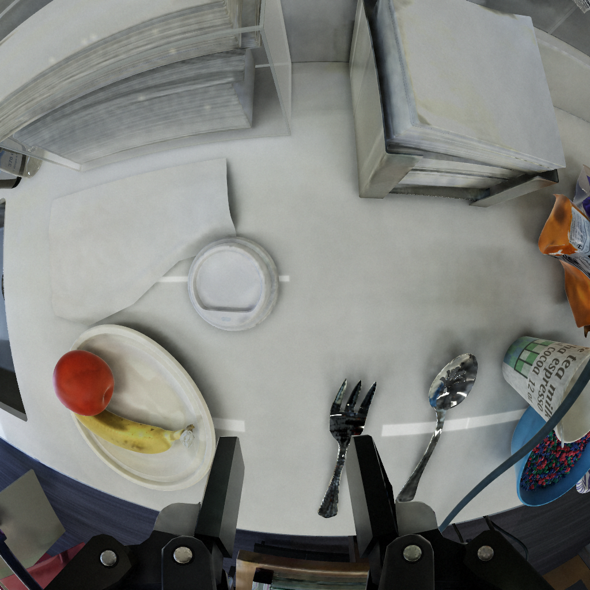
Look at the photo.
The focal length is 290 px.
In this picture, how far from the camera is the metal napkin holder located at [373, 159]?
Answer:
Approximately 18.4 cm.
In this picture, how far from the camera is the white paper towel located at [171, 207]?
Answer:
Approximately 27.4 cm.
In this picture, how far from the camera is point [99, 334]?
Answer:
Approximately 27.7 cm.
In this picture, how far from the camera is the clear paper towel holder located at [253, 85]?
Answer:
Approximately 16.7 cm.
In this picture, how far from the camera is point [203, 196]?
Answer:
Approximately 26.6 cm.
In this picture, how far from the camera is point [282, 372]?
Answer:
Approximately 28.3 cm.
